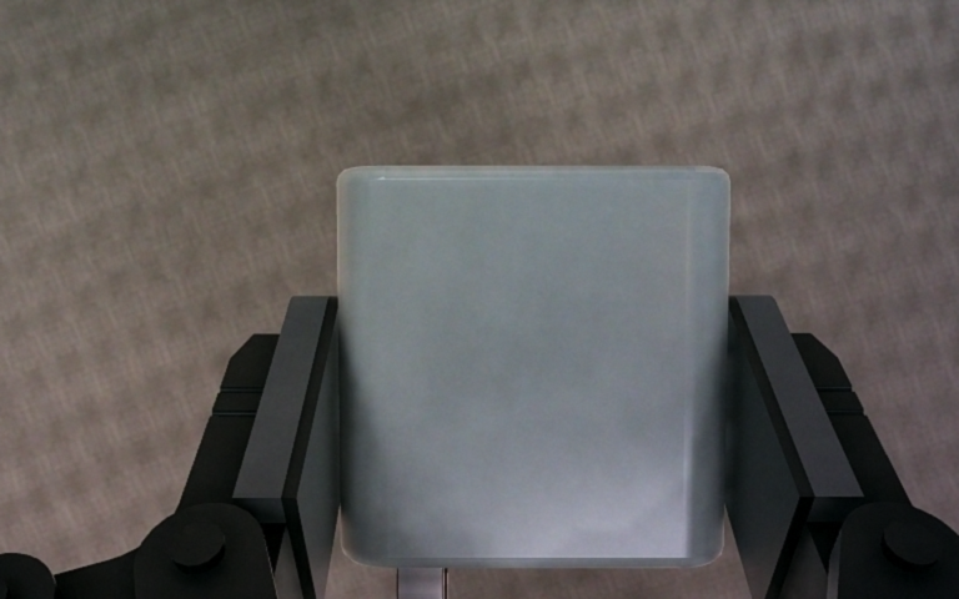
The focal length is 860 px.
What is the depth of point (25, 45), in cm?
17.7
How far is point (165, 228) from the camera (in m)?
0.180
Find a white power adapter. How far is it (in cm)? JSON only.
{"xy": [538, 305], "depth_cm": 10.8}
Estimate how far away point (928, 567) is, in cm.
8.0
